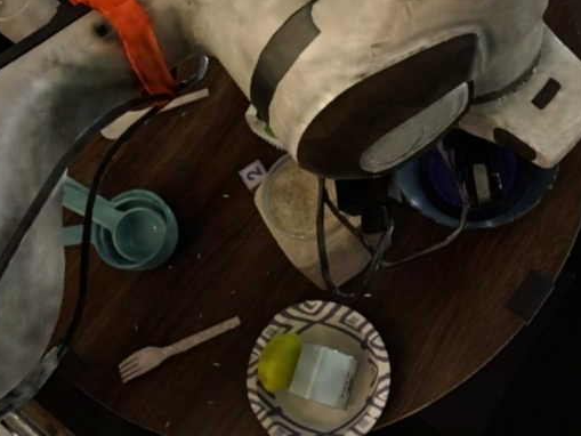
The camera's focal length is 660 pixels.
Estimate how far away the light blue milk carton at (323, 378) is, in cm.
61.2
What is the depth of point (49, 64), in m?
0.33
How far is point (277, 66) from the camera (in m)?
0.33
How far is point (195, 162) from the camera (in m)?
0.82
